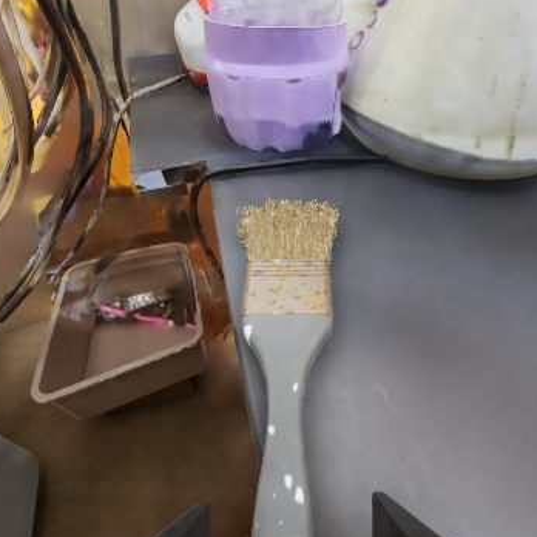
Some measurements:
Compared with the jaws, the small purple jar at <246, 85> is off to the left.
Along where the gripper points, the separation between its tips and the small purple jar at <246, 85> is 139 mm.
To line up with the point at <385, 111>, the gripper must shift right.
